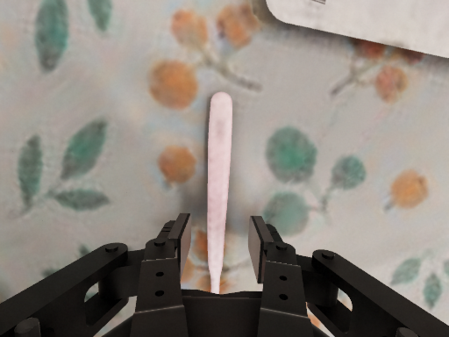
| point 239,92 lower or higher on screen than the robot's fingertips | Higher. |
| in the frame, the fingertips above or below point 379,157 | Below. |
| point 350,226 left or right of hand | Right. |
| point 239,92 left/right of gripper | Right. |
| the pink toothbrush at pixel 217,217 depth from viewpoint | 15 centimetres. |
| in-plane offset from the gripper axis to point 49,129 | Left by 10 centimetres; up by 6 centimetres. |
